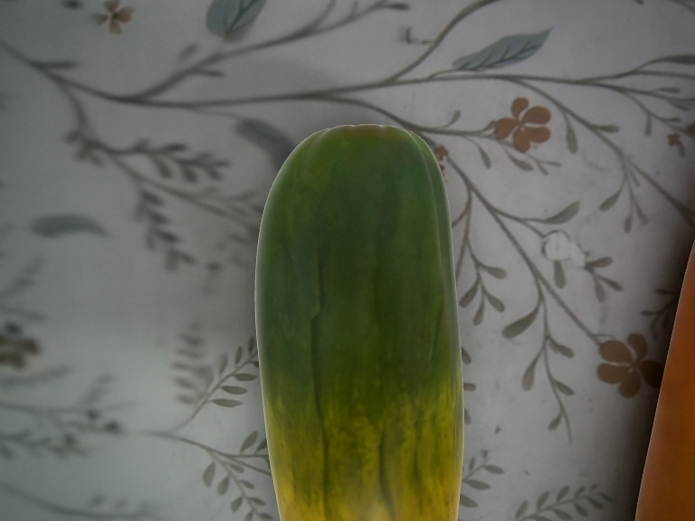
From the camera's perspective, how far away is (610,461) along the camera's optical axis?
0.185 meters

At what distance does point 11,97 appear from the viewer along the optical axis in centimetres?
19.0

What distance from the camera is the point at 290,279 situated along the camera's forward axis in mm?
143

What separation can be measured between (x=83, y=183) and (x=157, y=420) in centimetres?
7.4

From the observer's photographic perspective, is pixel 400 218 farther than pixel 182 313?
No

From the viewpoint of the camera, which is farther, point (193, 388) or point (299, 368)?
point (193, 388)

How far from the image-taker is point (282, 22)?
18.9cm

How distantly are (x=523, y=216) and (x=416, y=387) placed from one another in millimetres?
71

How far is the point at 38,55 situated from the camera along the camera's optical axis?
0.190 meters

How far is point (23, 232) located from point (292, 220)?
9.6cm

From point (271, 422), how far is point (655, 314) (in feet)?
0.378

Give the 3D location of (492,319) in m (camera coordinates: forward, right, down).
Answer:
(0.187, 0.042, 0.017)

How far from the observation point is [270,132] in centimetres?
18.9

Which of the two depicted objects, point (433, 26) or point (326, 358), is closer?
point (326, 358)

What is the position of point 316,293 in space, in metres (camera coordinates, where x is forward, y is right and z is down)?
(0.140, -0.007, 0.007)

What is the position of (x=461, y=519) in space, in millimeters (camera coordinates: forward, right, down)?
(186, 33, 76)

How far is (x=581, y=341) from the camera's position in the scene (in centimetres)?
18.6

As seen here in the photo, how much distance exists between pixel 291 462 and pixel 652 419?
109 mm

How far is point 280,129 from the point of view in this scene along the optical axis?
0.618 feet

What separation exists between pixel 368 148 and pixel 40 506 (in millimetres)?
144

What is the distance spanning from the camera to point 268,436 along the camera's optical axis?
0.154 m
